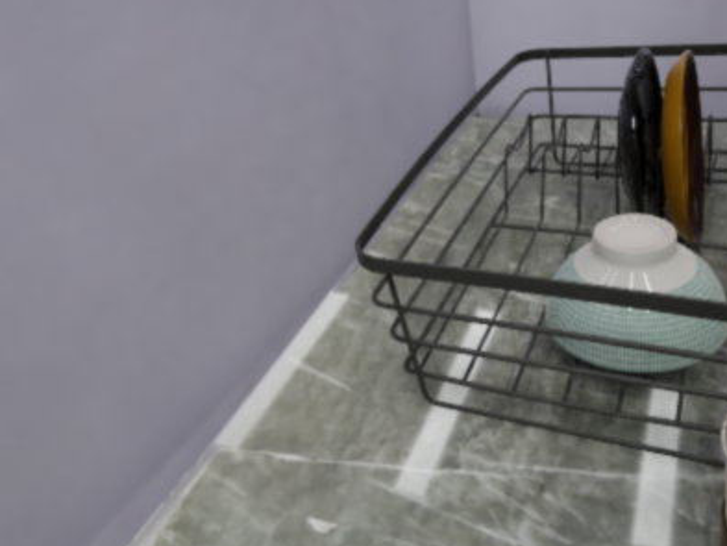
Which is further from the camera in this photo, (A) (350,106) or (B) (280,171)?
(A) (350,106)

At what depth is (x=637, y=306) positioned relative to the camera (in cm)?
34.8

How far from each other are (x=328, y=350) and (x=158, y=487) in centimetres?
14.9

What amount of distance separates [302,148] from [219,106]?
10.4cm

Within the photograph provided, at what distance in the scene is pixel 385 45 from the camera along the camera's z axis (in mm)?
649

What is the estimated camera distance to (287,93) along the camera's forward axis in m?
0.516

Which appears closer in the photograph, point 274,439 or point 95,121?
point 95,121

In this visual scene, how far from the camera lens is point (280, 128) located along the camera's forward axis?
1.686 ft

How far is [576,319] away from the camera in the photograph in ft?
1.445

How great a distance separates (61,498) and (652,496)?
31.3 cm

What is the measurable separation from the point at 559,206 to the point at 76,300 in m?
0.445

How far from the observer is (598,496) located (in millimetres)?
392

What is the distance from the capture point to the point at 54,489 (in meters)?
0.385

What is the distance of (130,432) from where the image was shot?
428 mm

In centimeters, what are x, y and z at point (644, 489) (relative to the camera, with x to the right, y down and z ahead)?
(14.9, 11.4, 39.2)

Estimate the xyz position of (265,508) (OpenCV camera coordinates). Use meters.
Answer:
(-0.056, 0.134, 0.419)

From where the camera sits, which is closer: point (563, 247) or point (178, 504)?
point (178, 504)

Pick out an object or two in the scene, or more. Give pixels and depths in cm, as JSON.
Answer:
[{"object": "black wire dish rack", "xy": [372, 263], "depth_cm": 40.8}]
